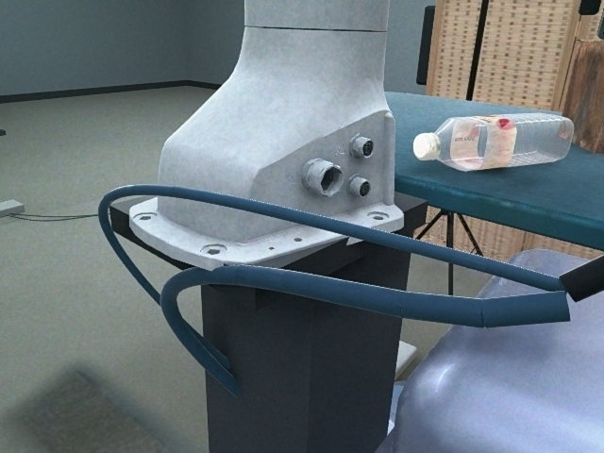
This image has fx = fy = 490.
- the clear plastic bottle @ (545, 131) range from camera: 601 mm
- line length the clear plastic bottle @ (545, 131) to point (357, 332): 367 mm
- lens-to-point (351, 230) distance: 237 mm
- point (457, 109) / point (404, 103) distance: 117 mm
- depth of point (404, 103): 1102 mm
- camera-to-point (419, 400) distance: 203 mm
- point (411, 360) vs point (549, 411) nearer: point (549, 411)
